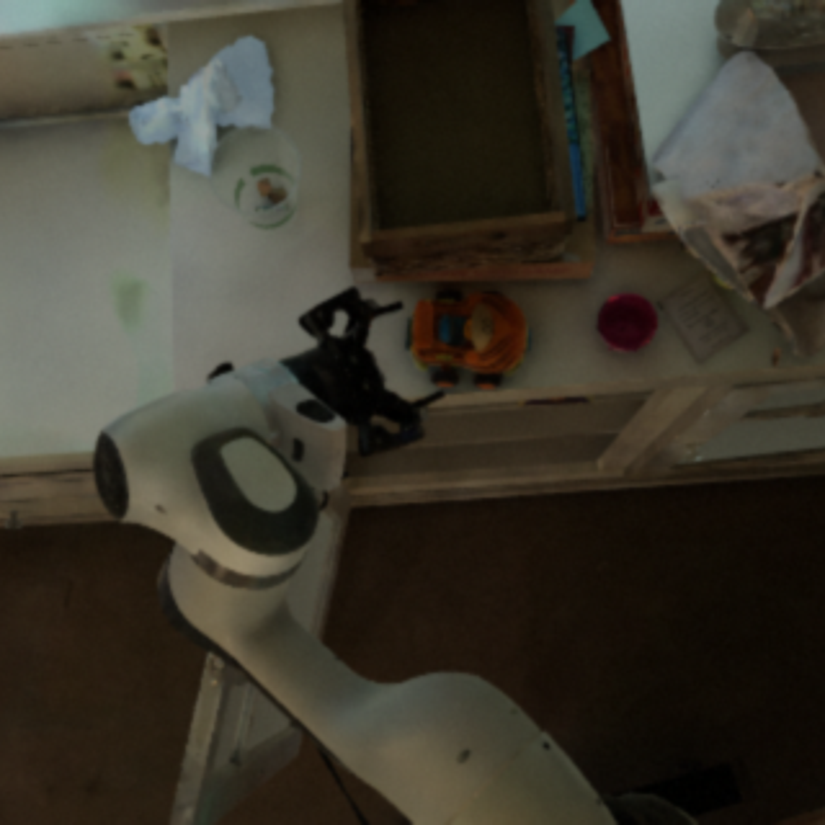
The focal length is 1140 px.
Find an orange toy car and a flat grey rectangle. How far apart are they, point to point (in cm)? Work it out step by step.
Orange toy car: pixel (473, 333), depth ≈ 111.5 cm
Flat grey rectangle: pixel (702, 313), depth ≈ 116.1 cm
Offset in the image plane ≈ 24.1 cm
Depth offset = 116.1 - 111.5 = 4.6 cm
Total distance = √(offset in the image plane² + depth offset²) = √(24.1² + 4.6²) = 24.5 cm
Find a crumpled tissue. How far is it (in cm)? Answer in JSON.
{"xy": [233, 88], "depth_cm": 122.5}
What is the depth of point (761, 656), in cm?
212.7
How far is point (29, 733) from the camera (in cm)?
225.0
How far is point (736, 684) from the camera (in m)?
2.12
